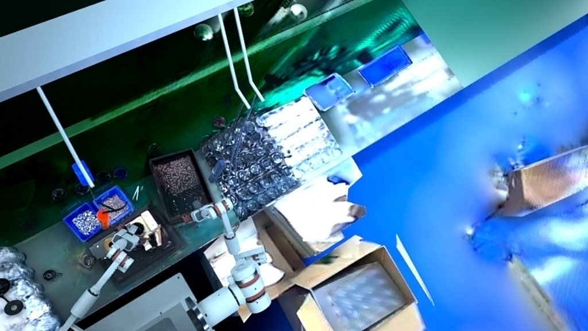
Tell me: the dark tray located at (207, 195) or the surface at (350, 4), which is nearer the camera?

the dark tray located at (207, 195)

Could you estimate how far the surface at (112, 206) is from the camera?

approximately 2.26 m

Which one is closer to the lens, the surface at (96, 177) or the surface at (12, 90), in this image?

the surface at (12, 90)

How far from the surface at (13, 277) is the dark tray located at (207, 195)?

approximately 0.87 m

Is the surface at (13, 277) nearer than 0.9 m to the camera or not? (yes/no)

no

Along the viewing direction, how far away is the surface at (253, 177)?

approximately 2.49 m

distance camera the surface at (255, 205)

approximately 2.44 m

